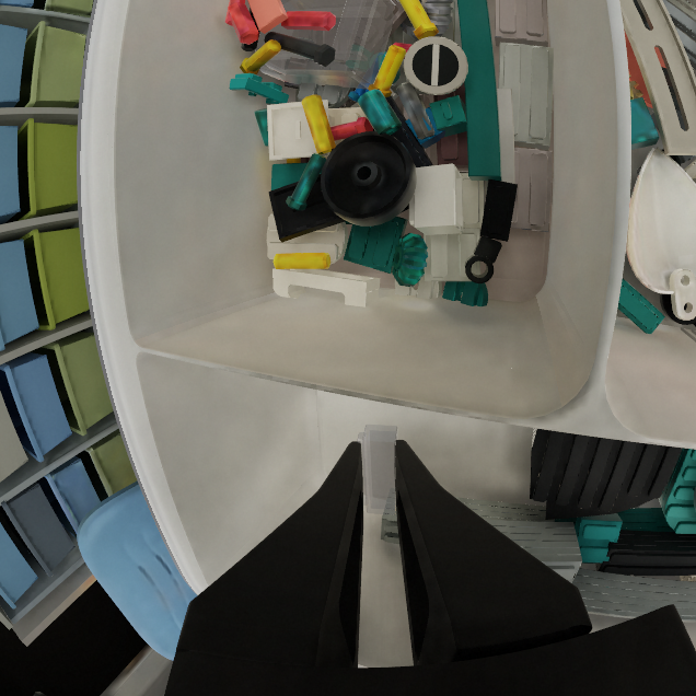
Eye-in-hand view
Prompt: Measure longest side of the teal fluted disc near 404,262.
Response: 1.5 centimeters

Prompt: Tell me the distance from the viewpoint to the teal fluted disc near 404,262.
A: 16.5 centimeters B: 10.1 centimeters C: 27.1 centimeters
Response: B

Prompt: In three-dimensional space, how far apart are the teal fluted disc near 404,262 and the slotted bar near 675,60?
A: 6.1 centimeters B: 10.0 centimeters
Response: B

